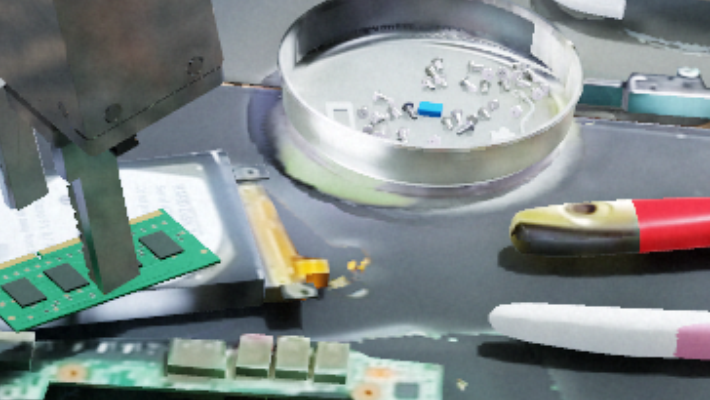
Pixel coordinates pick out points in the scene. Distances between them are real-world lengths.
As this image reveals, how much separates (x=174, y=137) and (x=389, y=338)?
11.6 cm

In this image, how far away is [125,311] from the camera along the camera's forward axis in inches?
53.56

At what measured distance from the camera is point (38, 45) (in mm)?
1227

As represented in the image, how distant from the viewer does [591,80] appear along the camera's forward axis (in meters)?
1.468

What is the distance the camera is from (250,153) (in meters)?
1.439

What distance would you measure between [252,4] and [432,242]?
0.137 metres

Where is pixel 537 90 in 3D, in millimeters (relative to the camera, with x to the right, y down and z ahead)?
(55, -33, 1464)

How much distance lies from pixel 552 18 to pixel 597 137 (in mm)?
67

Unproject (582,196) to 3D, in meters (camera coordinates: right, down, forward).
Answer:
(0.067, -0.001, 1.430)

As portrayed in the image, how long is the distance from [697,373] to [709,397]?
0.011 meters

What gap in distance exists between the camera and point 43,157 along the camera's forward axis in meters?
1.431

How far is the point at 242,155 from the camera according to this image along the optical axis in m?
1.438

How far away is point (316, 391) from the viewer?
1326 mm

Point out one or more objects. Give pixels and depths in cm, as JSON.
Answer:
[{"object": "metal screw tray", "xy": [326, 38], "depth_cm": 148.1}]

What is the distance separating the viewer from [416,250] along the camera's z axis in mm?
1402
